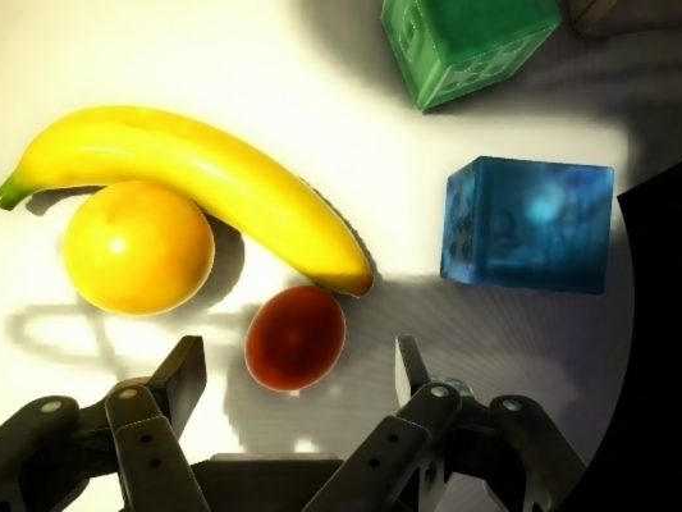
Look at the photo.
Q1. When you look at this photo, can you tell me which of the two, the spot at (228, 352) or the blue block at (499, 201), is positioned farther away from the camera that took it?
A1. spot at (228, 352)

Q2. Which sits in front relative to the camera, the yellow banana at (152, 138) or the spot at (451, 432)?
A2. spot at (451, 432)

Q3. Estimate the camera's range to the round yellow fruit at (152, 243). Answer in inches. Leave out the unit.
A3. 6.9

Q4. What is the depth value of the spot at (63, 370) in inches? Leave out the unit.
A4. 8.9

Q5. distance camera the small red fruit at (300, 344)
Answer in inches. Leave out the unit.
A5. 7.4

Q6. If you measured from the camera, would the spot at (599, 168) or the spot at (268, 36) be closer?
A6. spot at (599, 168)

Q7. I want to know how far the yellow banana at (152, 138) is from the blue block at (499, 201). Answer in inches. Leave out the unit.
A7. 5.9

